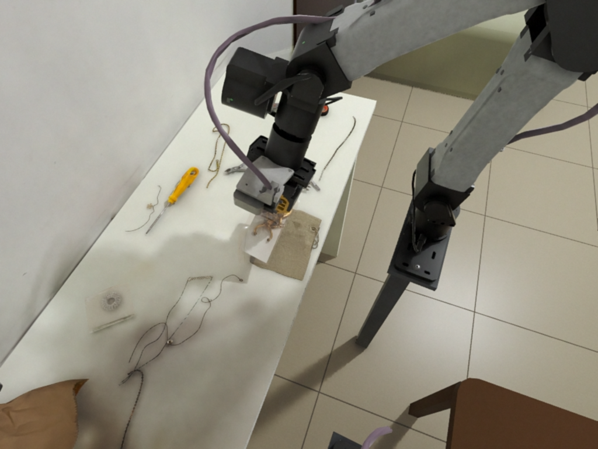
Prompt: Find how much deeper the spot at (543, 287) is than the yellow handled screwdriver at (188, 182) in this image. (in cm)
Response: Around 69.1 cm, I think.

Prompt: Estimate how far from the lens the spot at (490, 372) is. (in cm)
Response: About 122.0 cm from the camera.

Prompt: Which is closer: the spot at (495, 298), the clear bag at (103, 316)?
Response: Should be the clear bag at (103, 316).

Prompt: Compare the spot at (448, 49) with the spot at (220, 61): which one is closer to the camera?
Response: The spot at (220, 61).

Prompt: Of the two, the spot at (85, 24) and the spot at (289, 397), which is closest to the camera?
Response: Pretty sure it's the spot at (85, 24).

